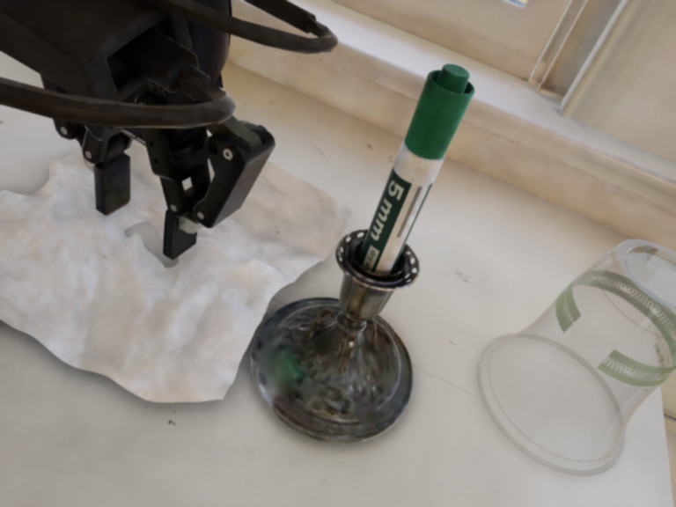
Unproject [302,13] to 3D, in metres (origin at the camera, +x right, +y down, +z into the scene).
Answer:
(-0.014, -0.091, 0.199)

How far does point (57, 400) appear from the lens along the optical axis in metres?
0.25

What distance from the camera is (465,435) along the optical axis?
29.1cm

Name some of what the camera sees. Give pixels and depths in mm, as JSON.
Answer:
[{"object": "marker", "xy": [393, 202], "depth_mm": 212}, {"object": "clear container", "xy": [617, 354], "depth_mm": 251}, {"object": "dark metal candlestick", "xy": [354, 376], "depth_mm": 277}]

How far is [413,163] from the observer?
7.77 inches

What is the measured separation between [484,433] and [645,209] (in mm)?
294

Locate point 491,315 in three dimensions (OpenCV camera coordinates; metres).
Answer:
(0.107, 0.043, 0.365)

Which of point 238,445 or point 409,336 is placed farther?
point 409,336

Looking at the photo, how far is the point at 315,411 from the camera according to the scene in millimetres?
268

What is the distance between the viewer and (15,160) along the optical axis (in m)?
0.36

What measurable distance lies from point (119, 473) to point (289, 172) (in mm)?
261

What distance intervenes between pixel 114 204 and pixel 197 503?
189 mm

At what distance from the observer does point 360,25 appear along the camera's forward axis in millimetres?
495

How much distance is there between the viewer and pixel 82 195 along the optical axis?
1.102 ft

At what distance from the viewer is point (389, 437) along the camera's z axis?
10.97 inches

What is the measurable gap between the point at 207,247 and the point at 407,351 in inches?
5.51

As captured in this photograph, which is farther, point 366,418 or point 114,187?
point 114,187

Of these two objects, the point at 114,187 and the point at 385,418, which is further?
the point at 114,187
